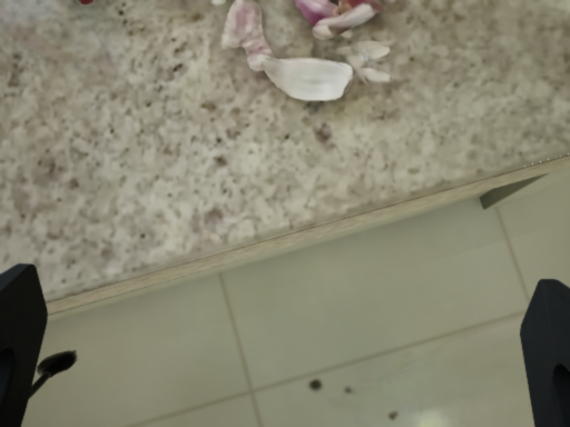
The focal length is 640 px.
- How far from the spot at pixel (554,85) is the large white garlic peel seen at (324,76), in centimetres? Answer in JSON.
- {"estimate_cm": 9.9}
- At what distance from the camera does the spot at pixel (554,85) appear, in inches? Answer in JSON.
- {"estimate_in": 10.7}
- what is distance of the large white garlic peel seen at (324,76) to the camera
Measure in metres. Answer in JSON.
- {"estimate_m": 0.262}
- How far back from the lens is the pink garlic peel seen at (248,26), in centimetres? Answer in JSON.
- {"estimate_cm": 27.0}
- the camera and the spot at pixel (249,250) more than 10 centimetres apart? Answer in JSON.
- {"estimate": true}
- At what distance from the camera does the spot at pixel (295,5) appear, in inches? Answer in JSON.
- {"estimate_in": 10.8}
